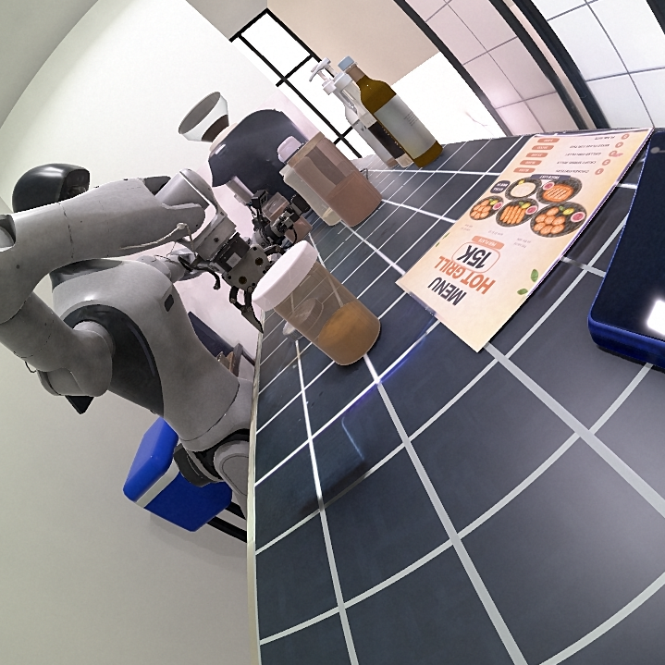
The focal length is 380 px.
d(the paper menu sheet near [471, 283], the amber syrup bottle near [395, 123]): 50.6 cm
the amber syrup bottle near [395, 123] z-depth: 68.6 cm
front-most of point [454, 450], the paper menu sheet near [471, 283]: point [454, 450]
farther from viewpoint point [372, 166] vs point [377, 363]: point [372, 166]
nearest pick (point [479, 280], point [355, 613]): point [355, 613]
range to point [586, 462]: 16.5 cm
